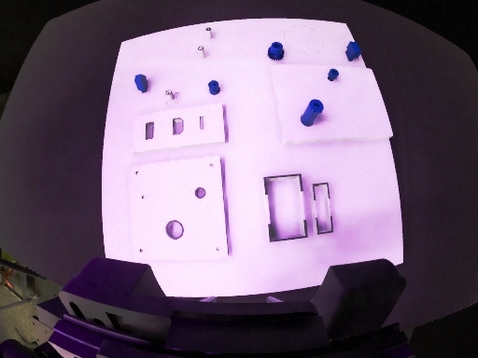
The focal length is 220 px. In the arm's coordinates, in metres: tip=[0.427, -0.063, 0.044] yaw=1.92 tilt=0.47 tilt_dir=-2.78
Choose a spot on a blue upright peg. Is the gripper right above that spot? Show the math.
Blue upright peg: pixel (315, 113)
Where the gripper would land: (242, 272)
Gap right in the image ≈ 0.073 m
Gap up in the image ≈ 0.163 m
Image right, in the arm's axes = (cos(yaw), sin(yaw)) = (cos(1.92), sin(1.92)) = (-0.342, 0.940)
Image up, in the arm's axes = (-sin(yaw), cos(yaw)) = (-0.940, -0.342)
Move = gap right * image right + gap up * image up = 0.073 * (-0.342, 0.940) + 0.163 * (-0.940, -0.342) = (-0.178, 0.013) m
New position = tip + move = (0.427, -0.063) + (-0.178, 0.013) = (0.249, -0.050) m
Length of the move = sqrt((-0.178)^2 + 0.013^2) = 0.178 m
Lined up (within 0.02 m)? 0.178 >= 0.02, so no
